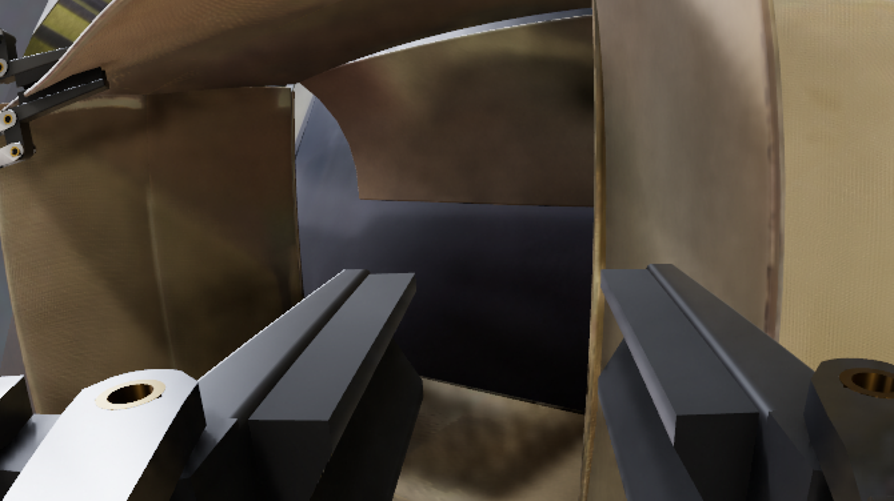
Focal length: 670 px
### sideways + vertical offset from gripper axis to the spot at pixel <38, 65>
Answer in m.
Left by 0.272 metres; up by 0.087 metres

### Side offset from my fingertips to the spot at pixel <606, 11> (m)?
Right by 0.034 metres

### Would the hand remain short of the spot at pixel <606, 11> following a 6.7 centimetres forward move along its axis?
Yes

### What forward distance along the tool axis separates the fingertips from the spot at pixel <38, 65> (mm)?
228 millimetres

